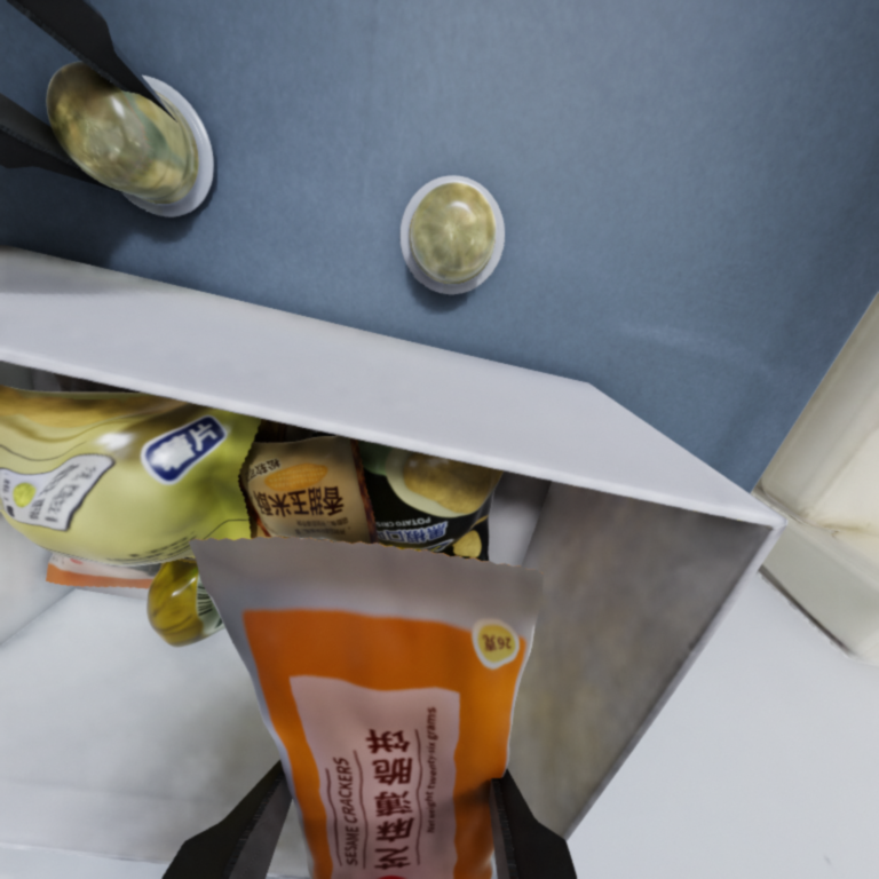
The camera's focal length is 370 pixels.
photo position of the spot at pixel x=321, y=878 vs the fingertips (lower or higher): lower
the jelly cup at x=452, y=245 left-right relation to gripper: right
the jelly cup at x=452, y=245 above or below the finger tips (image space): above
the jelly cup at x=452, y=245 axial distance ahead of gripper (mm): 28
